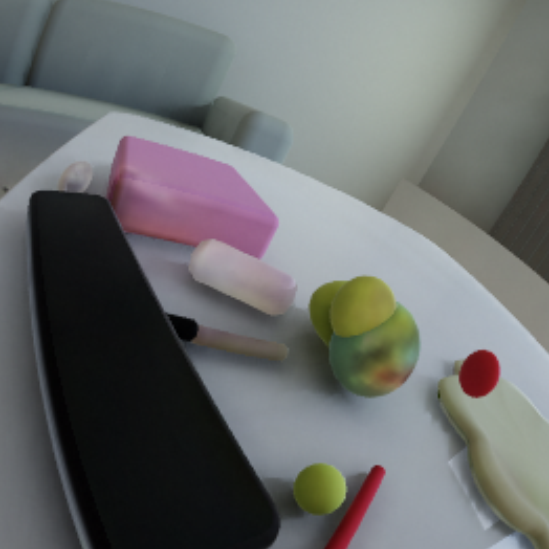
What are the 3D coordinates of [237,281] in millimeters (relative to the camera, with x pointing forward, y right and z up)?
(155, -15, -3)

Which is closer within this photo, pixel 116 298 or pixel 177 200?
pixel 116 298

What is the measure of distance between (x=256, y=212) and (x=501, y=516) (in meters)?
0.183

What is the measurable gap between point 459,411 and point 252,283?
0.115m

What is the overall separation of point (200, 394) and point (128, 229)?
115 millimetres

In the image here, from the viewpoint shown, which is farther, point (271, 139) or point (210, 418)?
point (271, 139)

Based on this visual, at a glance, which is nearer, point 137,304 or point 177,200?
point 137,304

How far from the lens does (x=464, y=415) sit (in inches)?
6.05

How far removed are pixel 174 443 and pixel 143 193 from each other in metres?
0.128

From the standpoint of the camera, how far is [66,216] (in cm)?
13.1

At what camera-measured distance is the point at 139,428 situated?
0.219 feet

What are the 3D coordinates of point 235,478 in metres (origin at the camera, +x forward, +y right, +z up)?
(0.066, -0.008, -0.040)

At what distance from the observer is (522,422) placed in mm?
198

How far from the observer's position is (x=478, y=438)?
142 millimetres

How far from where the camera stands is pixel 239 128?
111.8 centimetres

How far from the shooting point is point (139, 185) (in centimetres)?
16.3

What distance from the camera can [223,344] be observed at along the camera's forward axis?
125 mm

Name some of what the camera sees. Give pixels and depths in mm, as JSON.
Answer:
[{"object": "long black box", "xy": [122, 382], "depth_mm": 75}, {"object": "pale pink rounded block", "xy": [223, 258], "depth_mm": 155}, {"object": "small green ball", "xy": [313, 480], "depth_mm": 80}, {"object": "green toy", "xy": [365, 346], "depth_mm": 123}]
